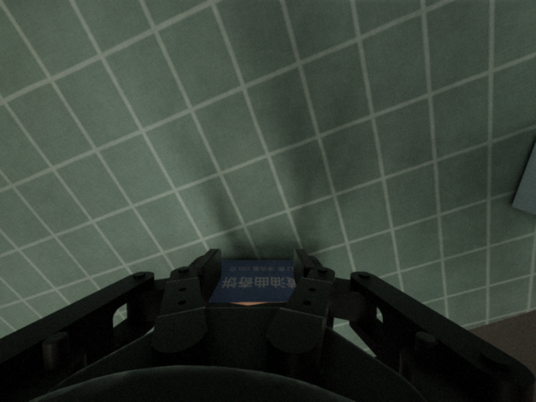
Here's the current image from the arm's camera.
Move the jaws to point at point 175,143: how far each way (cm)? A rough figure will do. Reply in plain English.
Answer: About 6 cm to the left and 8 cm up.
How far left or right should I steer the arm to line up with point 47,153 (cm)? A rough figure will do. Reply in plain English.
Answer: It comes to 15 cm to the left.
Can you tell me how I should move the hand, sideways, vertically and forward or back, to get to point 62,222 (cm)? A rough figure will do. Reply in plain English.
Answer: 16 cm to the left, 2 cm up and 3 cm forward to reach point 62,222.
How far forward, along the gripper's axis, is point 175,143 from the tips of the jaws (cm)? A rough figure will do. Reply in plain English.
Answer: Still 1 cm.
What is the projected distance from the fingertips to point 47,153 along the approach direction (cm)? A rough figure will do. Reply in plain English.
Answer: 1 cm along the approach axis.
